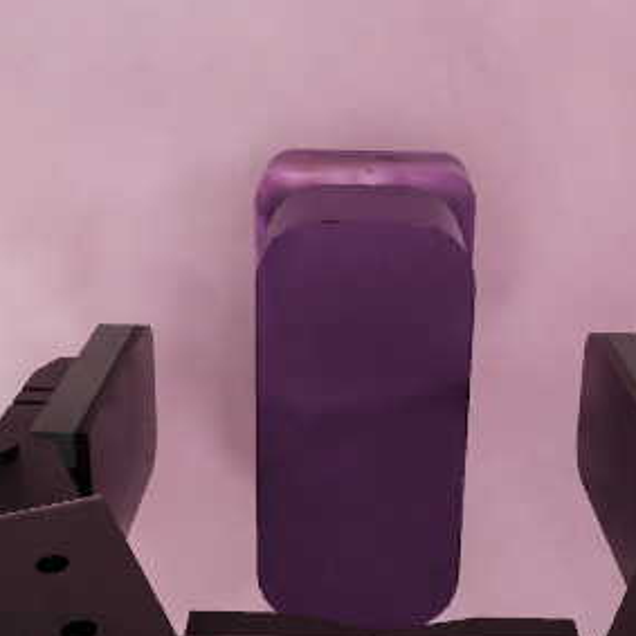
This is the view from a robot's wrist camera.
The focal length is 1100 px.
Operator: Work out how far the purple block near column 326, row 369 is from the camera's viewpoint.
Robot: 145 mm
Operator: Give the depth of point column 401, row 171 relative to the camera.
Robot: 159 mm
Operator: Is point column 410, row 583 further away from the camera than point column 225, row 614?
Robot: yes
